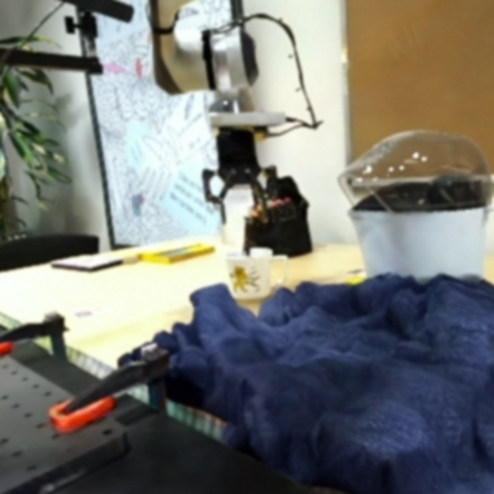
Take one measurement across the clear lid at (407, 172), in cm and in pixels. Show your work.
Physical size ~ 17.8 cm
Endpoints: (337, 181), (487, 164)
Size in the image = sqrt((487 - 337)**2 + (181 - 164)**2) = 151 px
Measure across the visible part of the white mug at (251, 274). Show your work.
Physical size ~ 11.5 cm
Endpoints: (228, 274), (288, 274)
Size in the image = 288 - 228 = 60 px
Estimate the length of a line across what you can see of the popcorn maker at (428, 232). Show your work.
Physical size ~ 15.5 cm
Endpoints: (355, 234), (486, 231)
Size in the image = sqrt((486 - 355)**2 + (234 - 231)**2) = 131 px
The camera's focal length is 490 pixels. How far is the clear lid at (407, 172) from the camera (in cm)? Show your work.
Depth = focal length * physical size / size in the image = 490 * 17.8 / 151 = 57.8 cm
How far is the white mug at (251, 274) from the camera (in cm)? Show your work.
Depth = focal length * physical size / size in the image = 490 * 11.5 / 60 = 93.9 cm
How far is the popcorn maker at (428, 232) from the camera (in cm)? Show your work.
Depth = focal length * physical size / size in the image = 490 * 15.5 / 131 = 58.0 cm
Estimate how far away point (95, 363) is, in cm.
70.7
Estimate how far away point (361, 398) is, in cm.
40.1
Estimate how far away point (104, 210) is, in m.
2.66
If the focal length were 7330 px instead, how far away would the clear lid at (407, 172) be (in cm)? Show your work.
Depth = focal length * physical size / size in the image = 7330 * 17.8 / 151 = 864.1 cm
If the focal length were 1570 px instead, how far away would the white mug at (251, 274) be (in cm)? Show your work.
Depth = focal length * physical size / size in the image = 1570 * 11.5 / 60 = 300.9 cm
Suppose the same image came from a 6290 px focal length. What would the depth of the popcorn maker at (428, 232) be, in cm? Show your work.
Depth = focal length * physical size / size in the image = 6290 * 15.5 / 131 = 744.2 cm
